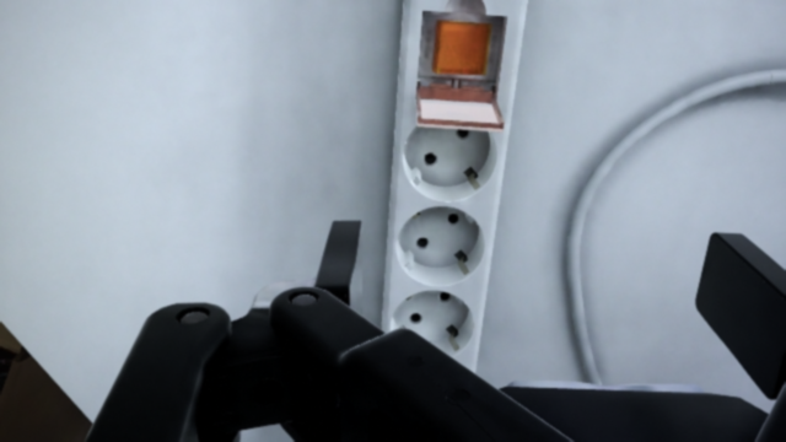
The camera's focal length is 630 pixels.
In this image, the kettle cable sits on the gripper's right.
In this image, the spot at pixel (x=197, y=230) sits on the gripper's left.
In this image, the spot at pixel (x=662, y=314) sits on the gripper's right.
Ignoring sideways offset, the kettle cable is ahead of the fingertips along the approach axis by 138mm.
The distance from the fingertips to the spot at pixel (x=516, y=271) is 170mm.
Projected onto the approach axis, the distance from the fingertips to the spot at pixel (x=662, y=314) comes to 145mm.
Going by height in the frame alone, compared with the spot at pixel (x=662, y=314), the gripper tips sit higher.
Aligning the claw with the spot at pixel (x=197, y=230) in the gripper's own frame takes 138mm to the left and 62mm down.
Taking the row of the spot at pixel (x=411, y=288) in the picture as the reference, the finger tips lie above it.
